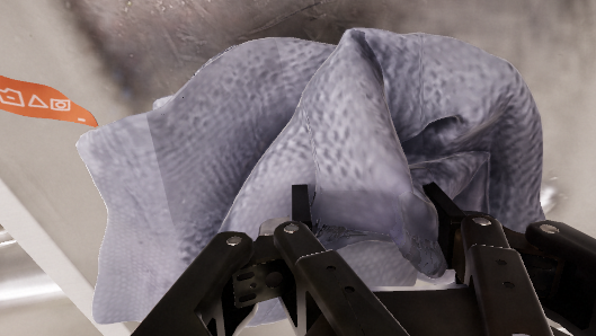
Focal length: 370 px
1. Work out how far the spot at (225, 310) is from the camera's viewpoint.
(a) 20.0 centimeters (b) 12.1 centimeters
(b)
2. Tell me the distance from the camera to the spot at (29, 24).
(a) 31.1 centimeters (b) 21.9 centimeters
(b)
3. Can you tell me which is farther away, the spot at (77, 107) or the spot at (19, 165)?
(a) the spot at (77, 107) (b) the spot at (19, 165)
(b)
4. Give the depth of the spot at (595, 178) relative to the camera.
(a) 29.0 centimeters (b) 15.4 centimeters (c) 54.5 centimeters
(a)
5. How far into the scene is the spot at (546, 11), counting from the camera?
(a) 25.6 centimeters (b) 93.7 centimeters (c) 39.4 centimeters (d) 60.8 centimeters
(a)
